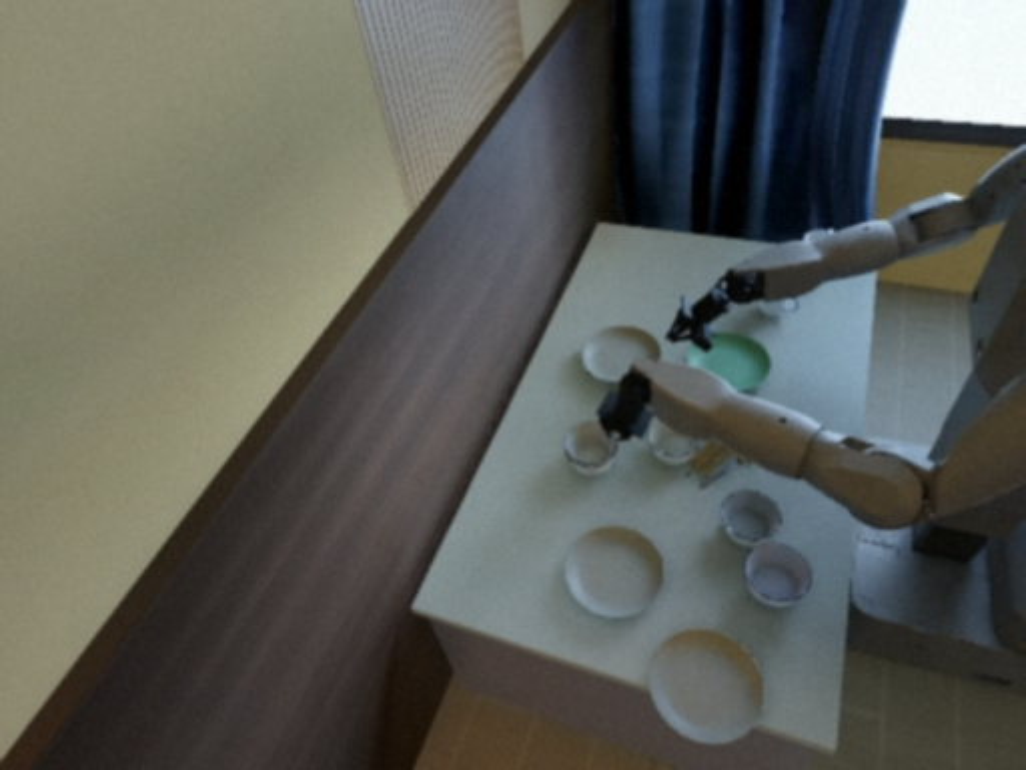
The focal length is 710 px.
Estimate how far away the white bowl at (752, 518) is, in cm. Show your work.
Real size ~ 11.3 cm
Edge pixels: (728, 495), (770, 537)
Apparent size = sqrt((770 - 728)**2 + (537 - 495)**2) = 59 px
Depth = focal length * real size / apparent size = 710 * 11.3 / 59 = 136.0 cm
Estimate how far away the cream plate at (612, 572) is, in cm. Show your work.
Real size ~ 19.5 cm
Edge pixels: (563, 571), (664, 571)
Apparent size = 664 - 563 = 101 px
Depth = focal length * real size / apparent size = 710 * 19.5 / 101 = 137.1 cm
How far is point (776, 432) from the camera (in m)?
1.107
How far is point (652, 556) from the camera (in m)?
1.392
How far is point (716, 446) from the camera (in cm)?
155.7
